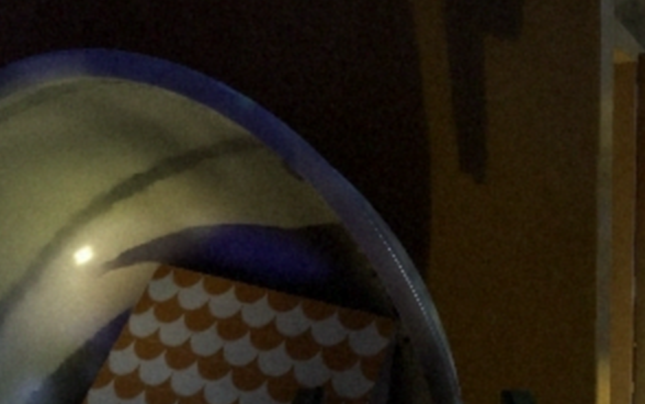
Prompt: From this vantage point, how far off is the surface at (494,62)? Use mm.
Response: 196 mm

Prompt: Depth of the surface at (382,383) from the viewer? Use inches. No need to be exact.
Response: 8 in

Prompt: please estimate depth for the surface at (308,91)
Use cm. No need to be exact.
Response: 23 cm

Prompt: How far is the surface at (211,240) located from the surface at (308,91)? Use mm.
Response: 62 mm

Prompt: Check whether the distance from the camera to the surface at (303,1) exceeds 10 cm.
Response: yes

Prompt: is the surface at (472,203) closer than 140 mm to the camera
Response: no

